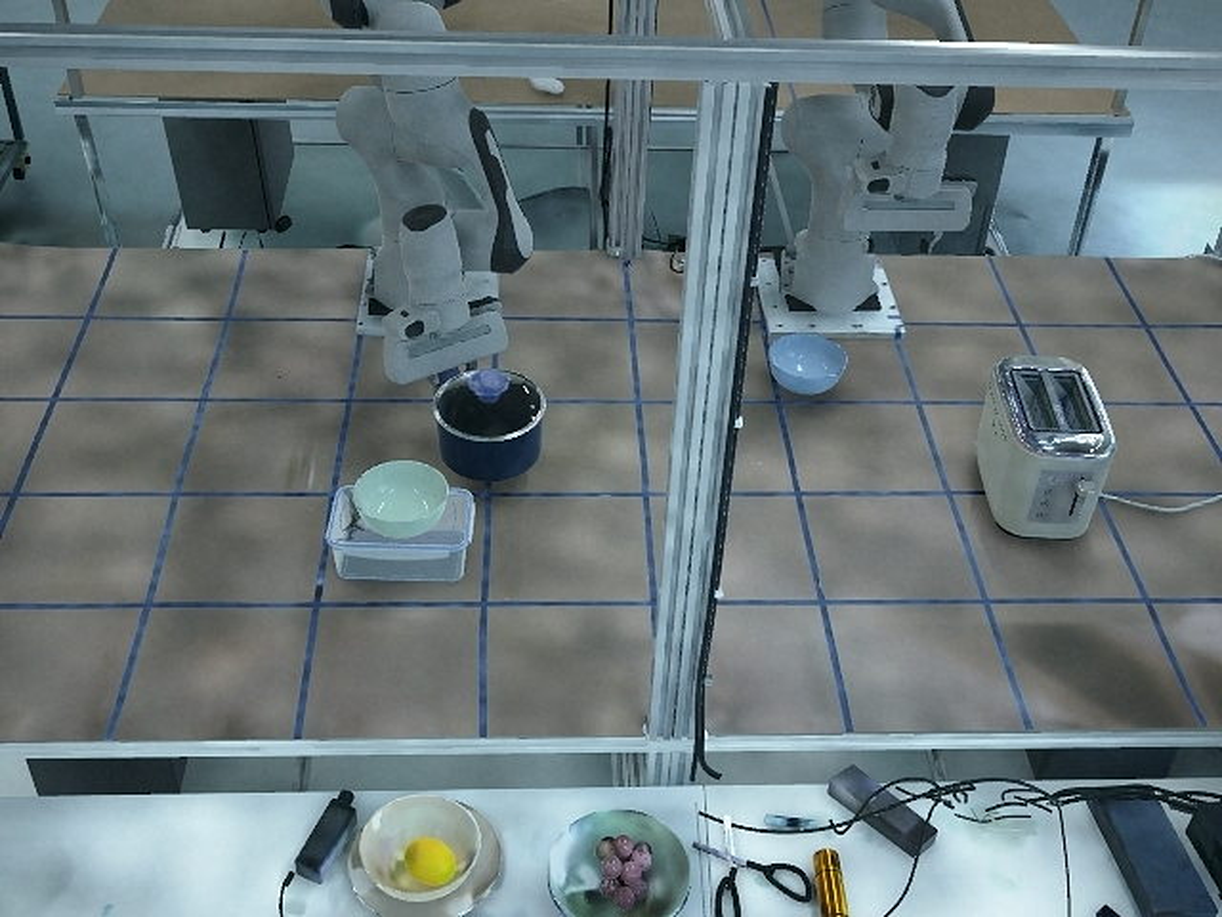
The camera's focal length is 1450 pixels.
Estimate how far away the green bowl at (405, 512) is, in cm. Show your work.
Physical size ≈ 13.1 cm
Opposite edges: (353, 499), (446, 499)
Size in the image = 446 - 353 = 93 px
Depth = focal length · physical size / size in the image = 1450 · 13.1 / 93 = 204.2 cm
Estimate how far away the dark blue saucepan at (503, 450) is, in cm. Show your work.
Physical size ≈ 15.5 cm
Opposite edges: (441, 452), (542, 449)
Size in the image = √((542 - 441)² + (452 - 449)²) = 101 px
Depth = focal length · physical size / size in the image = 1450 · 15.5 / 101 = 222.5 cm
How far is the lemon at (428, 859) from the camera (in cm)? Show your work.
Physical size ≈ 6.5 cm
Opposite edges: (411, 842), (449, 880)
Size in the image = √((449 - 411)² + (880 - 842)²) = 54 px
Depth = focal length · physical size / size in the image = 1450 · 6.5 / 54 = 174.5 cm
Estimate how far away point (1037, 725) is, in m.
1.929
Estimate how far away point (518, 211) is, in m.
2.217
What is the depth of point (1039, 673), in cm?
200.1
